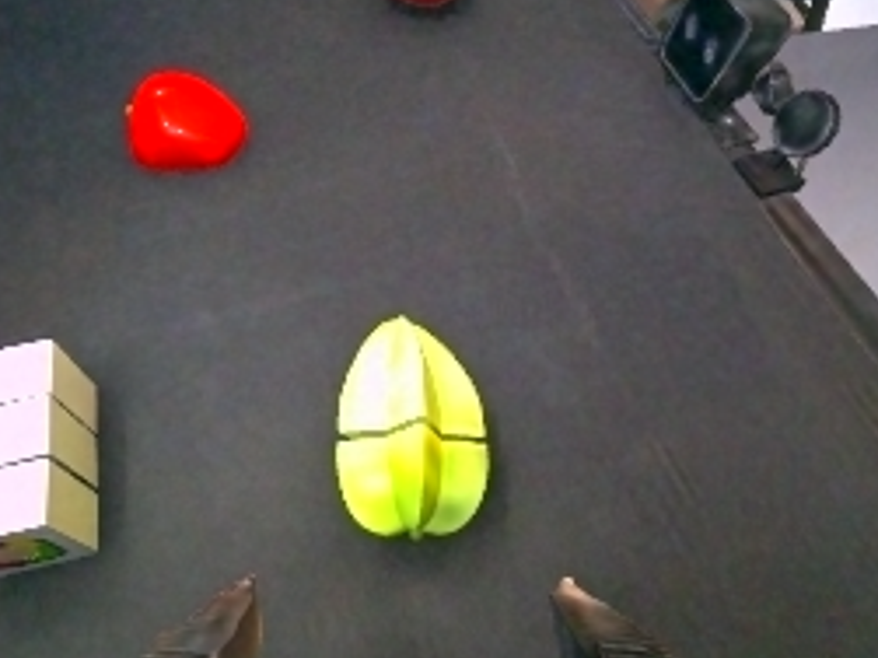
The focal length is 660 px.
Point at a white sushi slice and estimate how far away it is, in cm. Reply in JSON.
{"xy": [54, 428], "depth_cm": 21.4}
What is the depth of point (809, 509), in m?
0.230
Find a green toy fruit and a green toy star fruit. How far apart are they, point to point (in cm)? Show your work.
Green toy fruit: pixel (400, 379), depth: about 21.8 cm
Green toy star fruit: pixel (400, 484), depth: about 20.3 cm
Gap across the image: about 3.2 cm
Depth gap = 21.8 - 20.3 = 1.5 cm
Total distance = sqrt(gap across the image^2 + depth gap^2) = sqrt(3.2^2 + 1.5^2) = 3.5 cm
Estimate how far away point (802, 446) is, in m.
0.242
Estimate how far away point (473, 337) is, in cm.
26.8
